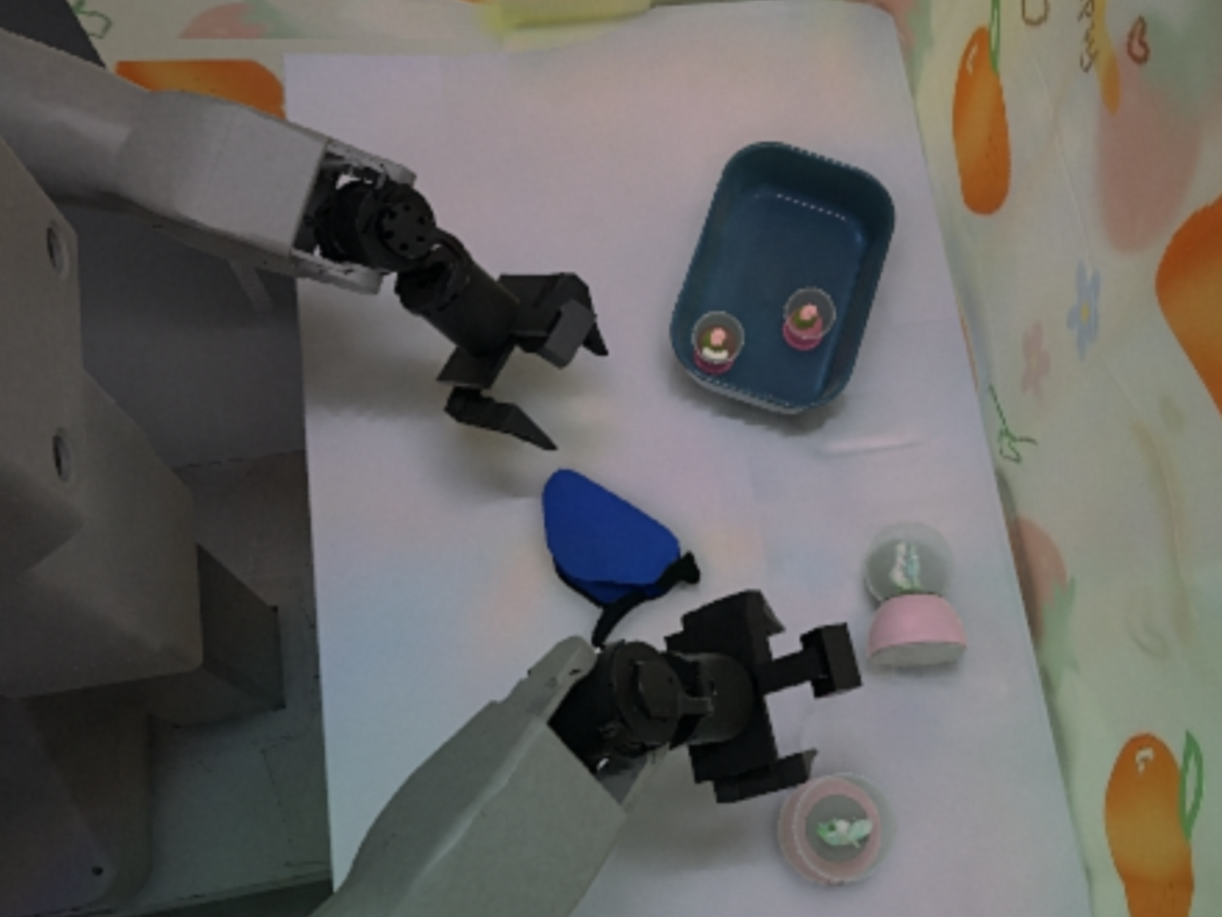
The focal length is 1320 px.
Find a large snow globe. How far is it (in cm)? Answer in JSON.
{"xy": [851, 846], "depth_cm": 97.6}
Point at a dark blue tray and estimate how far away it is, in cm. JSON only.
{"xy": [776, 237], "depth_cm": 125.1}
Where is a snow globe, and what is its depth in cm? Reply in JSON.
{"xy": [906, 609], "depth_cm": 108.0}
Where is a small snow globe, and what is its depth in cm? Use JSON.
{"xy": [709, 345], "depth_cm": 114.3}
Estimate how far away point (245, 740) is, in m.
1.513
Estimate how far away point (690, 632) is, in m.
0.908
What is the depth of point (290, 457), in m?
1.620
